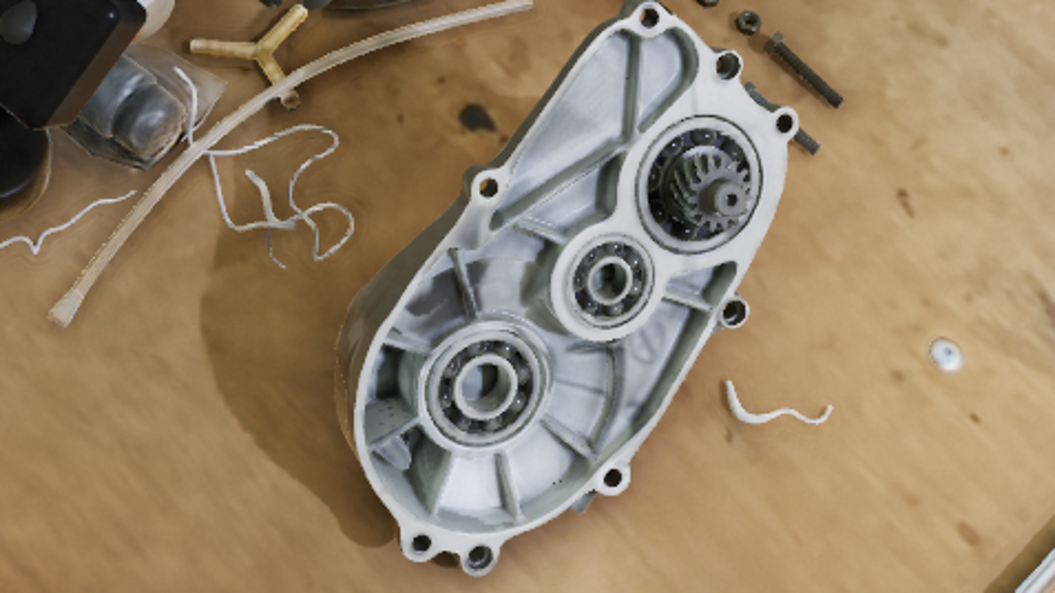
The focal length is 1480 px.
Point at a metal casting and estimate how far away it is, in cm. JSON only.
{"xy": [602, 186], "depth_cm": 49.7}
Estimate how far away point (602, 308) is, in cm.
49.8
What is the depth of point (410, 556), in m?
0.483
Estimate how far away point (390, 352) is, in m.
0.505
